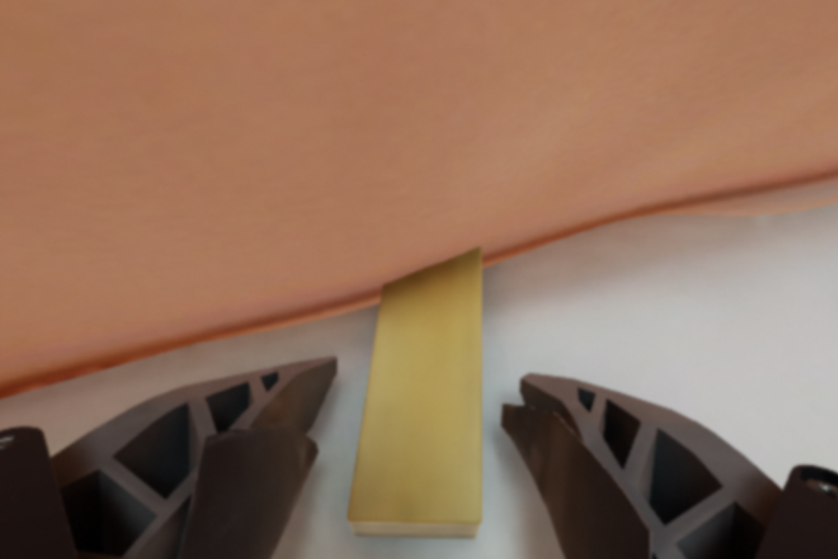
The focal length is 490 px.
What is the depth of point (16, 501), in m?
0.05
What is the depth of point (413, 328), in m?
0.13
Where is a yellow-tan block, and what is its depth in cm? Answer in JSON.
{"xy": [407, 413], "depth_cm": 11.6}
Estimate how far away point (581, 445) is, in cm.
7.2
